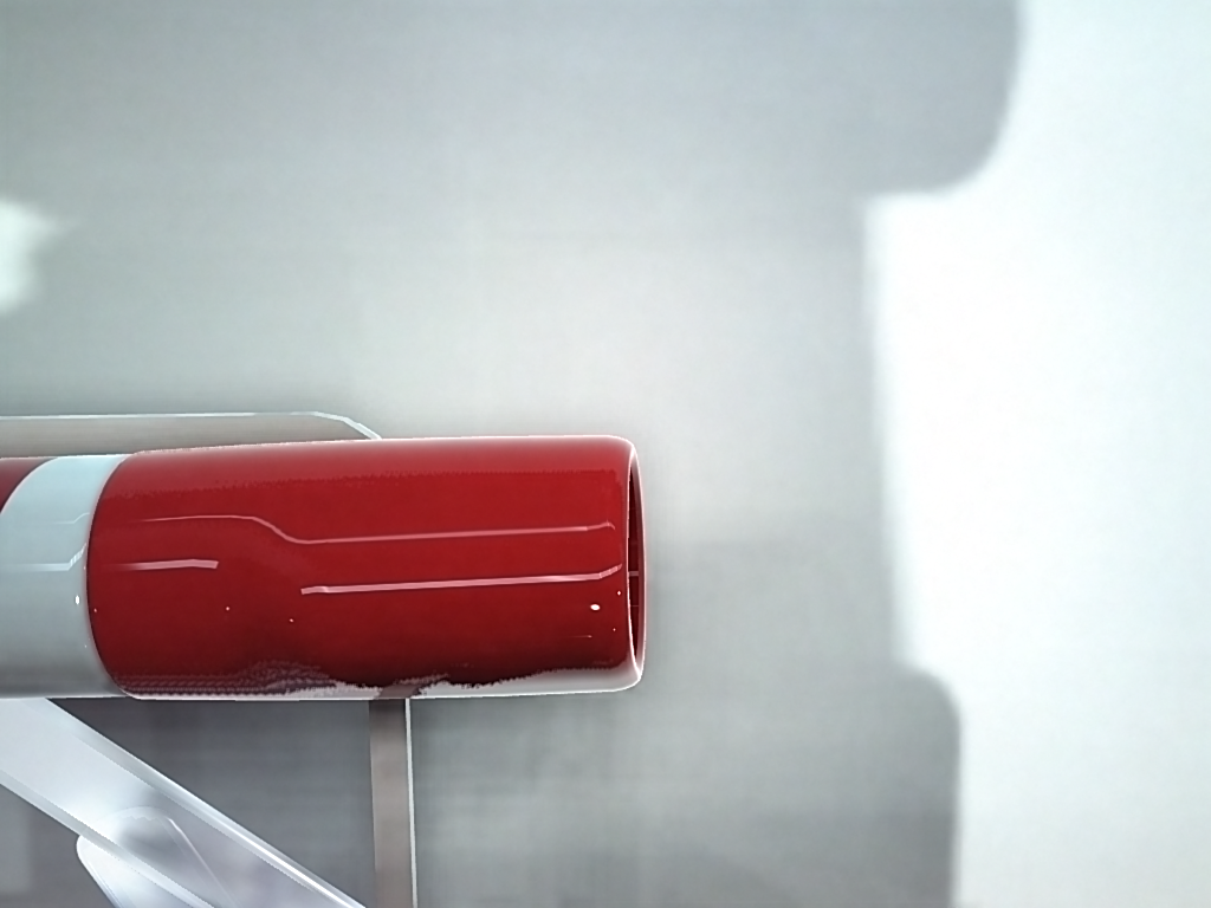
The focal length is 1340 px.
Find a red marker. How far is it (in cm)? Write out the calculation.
Pixel: (257, 610)
Opposite edges: (318, 441), (324, 699)
Apparent size = sqrt((324 - 318)^2 + (699 - 441)^2) = 258 px
True size ≈ 1.5 cm
Distance from the camera = focal length * true size / apparent size = 1340 * 1.5 / 258 = 7.8 cm
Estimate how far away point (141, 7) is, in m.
0.11
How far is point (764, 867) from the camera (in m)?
0.12
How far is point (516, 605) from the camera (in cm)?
7.1
